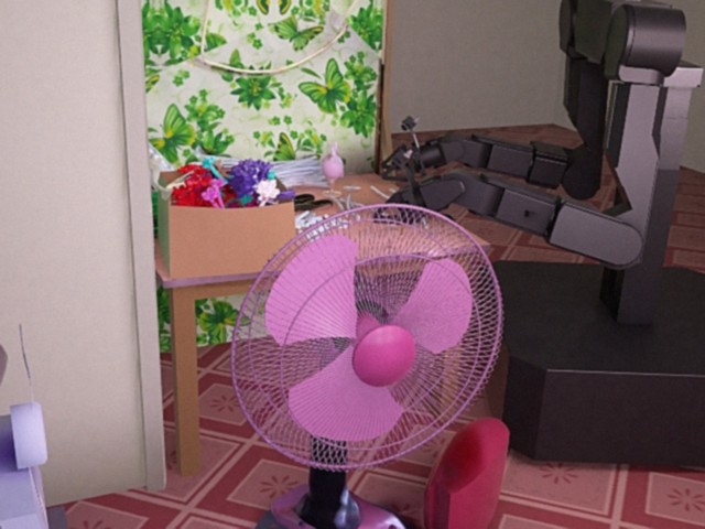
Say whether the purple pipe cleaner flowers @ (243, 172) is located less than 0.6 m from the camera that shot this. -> no
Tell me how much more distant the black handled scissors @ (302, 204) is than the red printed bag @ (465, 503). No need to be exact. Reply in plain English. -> Looks like 0.5 m.
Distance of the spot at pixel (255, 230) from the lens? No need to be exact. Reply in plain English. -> About 1.5 m from the camera.
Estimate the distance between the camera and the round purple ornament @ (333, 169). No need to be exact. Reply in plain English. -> I'd estimate 2.0 m.
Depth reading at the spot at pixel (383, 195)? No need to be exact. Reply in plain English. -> Maybe 2.0 m.
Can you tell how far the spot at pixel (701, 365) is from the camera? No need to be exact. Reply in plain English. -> The spot at pixel (701, 365) sits about 1.7 m away.
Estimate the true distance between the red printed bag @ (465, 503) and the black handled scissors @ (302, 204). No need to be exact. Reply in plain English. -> Straight line: 0.8 m.
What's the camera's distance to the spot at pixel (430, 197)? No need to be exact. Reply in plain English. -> Roughly 1.6 m from the viewpoint.
